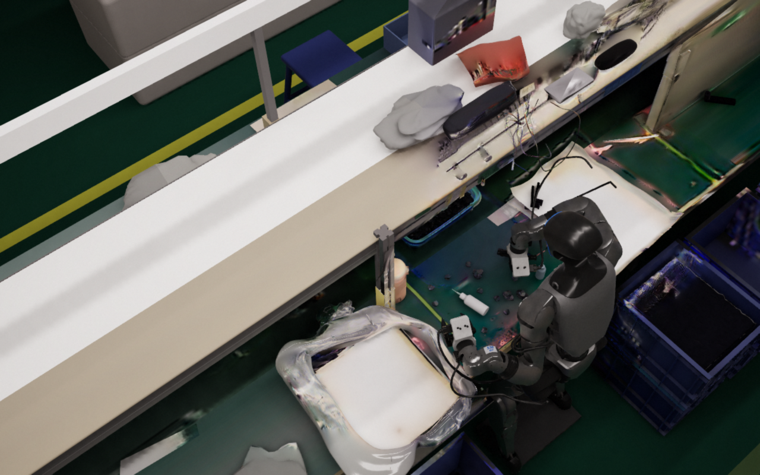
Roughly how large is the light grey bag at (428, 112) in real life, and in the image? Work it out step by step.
True size ~ 27.6 cm
Endpoints: (375, 134), (462, 98)
Size in pixels = sqrt((462 - 375)**2 + (134 - 98)**2) = 94 px
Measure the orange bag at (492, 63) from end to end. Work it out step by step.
True size ~ 18.4 cm
Endpoints: (466, 69), (525, 56)
Size in pixels = sqrt((525 - 466)**2 + (69 - 56)**2) = 60 px
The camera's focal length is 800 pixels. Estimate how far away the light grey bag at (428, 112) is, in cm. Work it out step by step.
Depth = focal length * true size / size in pixels = 800 * 27.6 / 94 = 234.9 cm
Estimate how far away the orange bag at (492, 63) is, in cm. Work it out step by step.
Depth = focal length * true size / size in pixels = 800 * 18.4 / 60 = 245.3 cm
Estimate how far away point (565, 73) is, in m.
2.379
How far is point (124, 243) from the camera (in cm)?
208.5
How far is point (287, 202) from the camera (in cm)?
213.4
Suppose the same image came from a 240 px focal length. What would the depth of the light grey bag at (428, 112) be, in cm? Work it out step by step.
Depth = focal length * true size / size in pixels = 240 * 27.6 / 94 = 70.5 cm
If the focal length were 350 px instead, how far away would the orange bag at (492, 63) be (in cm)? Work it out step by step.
Depth = focal length * true size / size in pixels = 350 * 18.4 / 60 = 107.3 cm
